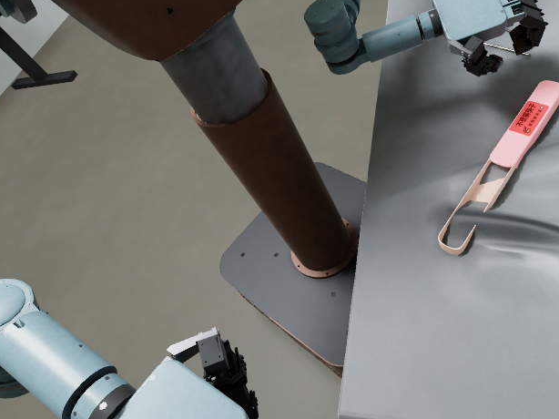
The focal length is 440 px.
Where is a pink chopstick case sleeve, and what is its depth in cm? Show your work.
Location: (514, 146)
Opposite edges: (517, 116), (540, 132)
Span in the image = √((540 - 517)² + (132 - 116)²) = 28 px
Real span ≈ 4.4 cm
Depth = focal length × real span / span in the image = 440 × 4.4 / 28 = 69.1 cm
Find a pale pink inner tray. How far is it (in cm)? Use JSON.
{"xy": [490, 190], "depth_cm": 65.7}
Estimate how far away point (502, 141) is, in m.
0.681
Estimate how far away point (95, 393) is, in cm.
33.3
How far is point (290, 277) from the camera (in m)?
1.191
